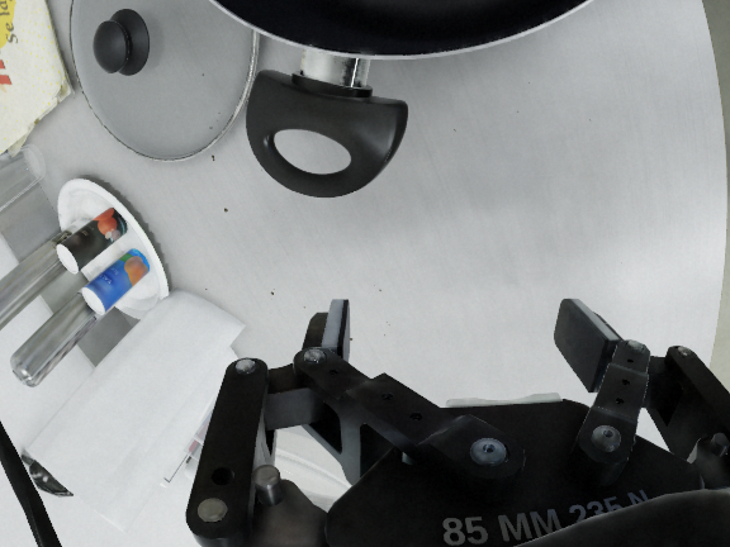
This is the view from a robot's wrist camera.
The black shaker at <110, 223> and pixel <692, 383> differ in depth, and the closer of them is pixel <692, 383>.
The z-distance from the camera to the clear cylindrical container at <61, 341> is 39.6 centimeters.
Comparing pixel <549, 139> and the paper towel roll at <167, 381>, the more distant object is the paper towel roll at <167, 381>.
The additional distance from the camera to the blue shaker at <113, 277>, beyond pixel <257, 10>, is 25.8 centimeters.
